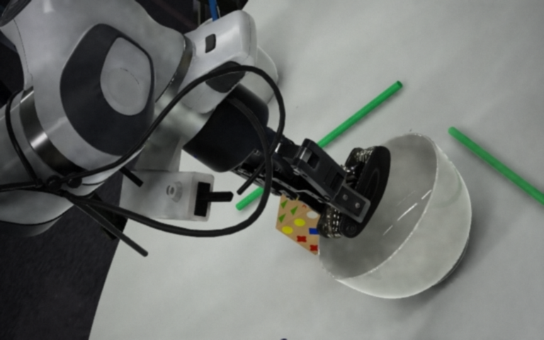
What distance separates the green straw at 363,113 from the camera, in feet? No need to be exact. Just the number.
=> 6
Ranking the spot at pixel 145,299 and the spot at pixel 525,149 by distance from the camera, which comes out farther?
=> spot at pixel 145,299
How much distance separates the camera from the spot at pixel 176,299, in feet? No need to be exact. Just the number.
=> 7
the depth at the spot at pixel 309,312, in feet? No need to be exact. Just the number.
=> 6
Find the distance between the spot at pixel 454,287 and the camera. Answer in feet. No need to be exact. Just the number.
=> 5
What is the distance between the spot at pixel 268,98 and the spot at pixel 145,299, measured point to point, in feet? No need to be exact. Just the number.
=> 1
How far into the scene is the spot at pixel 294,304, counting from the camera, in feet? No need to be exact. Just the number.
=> 6
